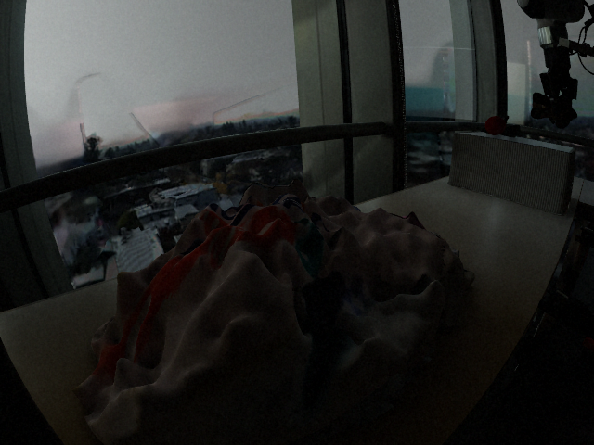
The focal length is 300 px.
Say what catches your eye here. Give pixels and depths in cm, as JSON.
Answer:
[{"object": "rectangular container", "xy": [489, 170], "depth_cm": 68.3}, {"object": "crumpled cloth", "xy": [305, 392], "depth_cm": 17.0}]

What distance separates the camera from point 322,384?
0.17 metres

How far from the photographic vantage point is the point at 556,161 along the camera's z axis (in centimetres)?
51.4

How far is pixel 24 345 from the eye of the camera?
24.8cm

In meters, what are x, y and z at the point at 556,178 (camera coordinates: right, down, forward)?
(0.638, -0.108, 0.523)

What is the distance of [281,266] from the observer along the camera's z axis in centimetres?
19.5

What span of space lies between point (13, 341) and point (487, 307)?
2.073 feet

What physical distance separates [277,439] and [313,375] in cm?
5.6

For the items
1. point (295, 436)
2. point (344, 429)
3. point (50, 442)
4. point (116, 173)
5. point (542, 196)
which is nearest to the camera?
point (50, 442)

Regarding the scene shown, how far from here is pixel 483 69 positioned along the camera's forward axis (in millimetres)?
1250

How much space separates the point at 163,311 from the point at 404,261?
0.23m

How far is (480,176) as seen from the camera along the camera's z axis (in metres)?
0.71

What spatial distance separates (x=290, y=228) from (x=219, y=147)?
14.29 inches

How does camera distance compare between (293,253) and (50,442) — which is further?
(293,253)

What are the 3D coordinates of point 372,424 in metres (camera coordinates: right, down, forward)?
(0.060, 0.159, 0.190)

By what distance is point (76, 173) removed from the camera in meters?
0.40

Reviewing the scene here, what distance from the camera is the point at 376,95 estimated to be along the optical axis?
769 millimetres

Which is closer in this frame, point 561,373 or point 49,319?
point 561,373
